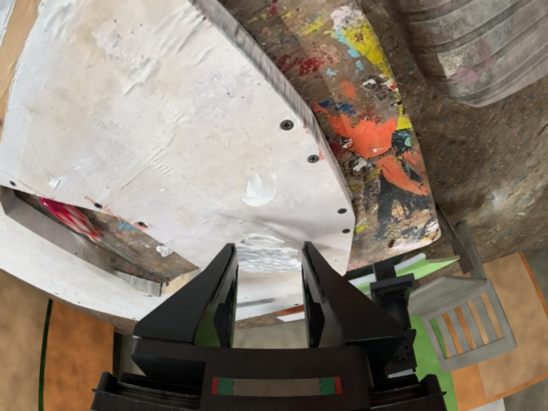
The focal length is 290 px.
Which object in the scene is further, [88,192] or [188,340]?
[88,192]

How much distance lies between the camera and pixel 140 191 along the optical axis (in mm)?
214

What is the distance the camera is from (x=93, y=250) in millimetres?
335

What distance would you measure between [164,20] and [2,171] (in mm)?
218

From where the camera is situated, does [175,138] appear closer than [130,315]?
Yes

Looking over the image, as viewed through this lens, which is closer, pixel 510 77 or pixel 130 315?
pixel 510 77

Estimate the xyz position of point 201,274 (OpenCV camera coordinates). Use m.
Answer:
(-0.030, 0.028, 0.112)

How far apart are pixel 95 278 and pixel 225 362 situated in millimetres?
400

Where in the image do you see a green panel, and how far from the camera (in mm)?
[410, 265], 603 mm

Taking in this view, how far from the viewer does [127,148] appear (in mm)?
177

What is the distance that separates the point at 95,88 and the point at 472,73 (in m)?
0.37

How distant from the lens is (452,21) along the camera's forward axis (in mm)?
205

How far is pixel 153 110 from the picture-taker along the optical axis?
0.15m

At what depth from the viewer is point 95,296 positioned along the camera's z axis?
0.44 meters

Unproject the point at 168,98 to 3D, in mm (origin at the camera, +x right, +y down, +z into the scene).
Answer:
(-61, -62, 149)

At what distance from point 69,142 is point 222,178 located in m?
0.12

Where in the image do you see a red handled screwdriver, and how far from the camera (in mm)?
[69,215], 261 mm

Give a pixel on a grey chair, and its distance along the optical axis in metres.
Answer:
(439, 300), 1.250 metres

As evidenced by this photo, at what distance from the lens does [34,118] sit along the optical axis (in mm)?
143

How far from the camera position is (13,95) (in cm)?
12.5
